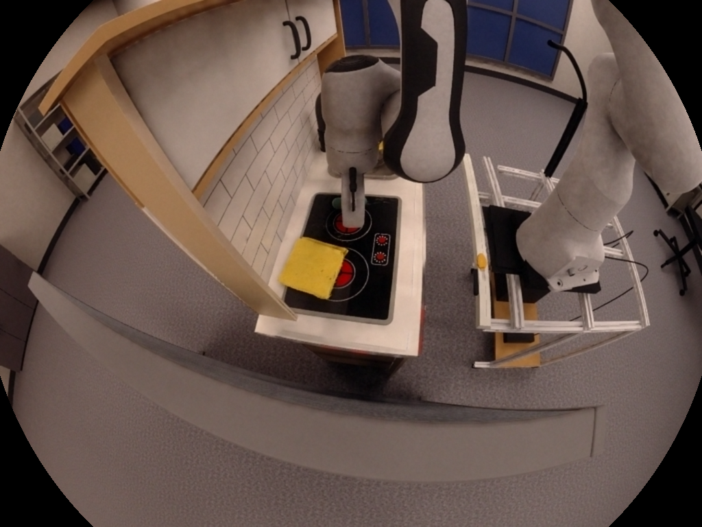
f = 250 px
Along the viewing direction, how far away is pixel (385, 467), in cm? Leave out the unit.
12.1

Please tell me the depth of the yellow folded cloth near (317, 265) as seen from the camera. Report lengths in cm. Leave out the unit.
45.4

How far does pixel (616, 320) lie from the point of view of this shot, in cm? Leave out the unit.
85.8

